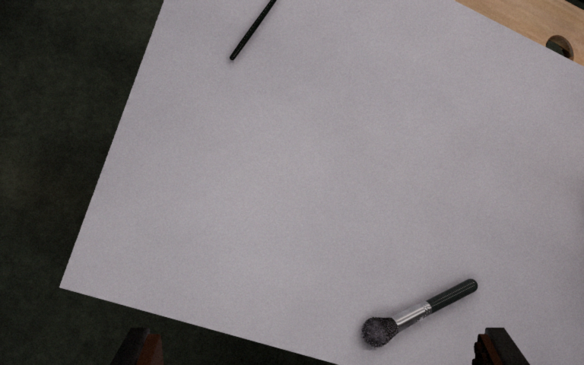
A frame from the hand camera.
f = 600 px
| the spot at <11, 265>-the thin black brush near <237, 48> closer to camera | The thin black brush near <237, 48> |
| d(the spot at <258, 150>, the spot at <58, 139>) | 73.7 cm |
| camera-to-thick black makeup brush near <376, 326> distance | 68.5 cm |
| depth to the spot at <334, 128> | 72.4 cm |
| depth of the spot at <258, 150> | 68.9 cm |
| the spot at <60, 107> depth value | 127.6 cm |
| distance camera to the spot at <528, 327> | 77.9 cm |
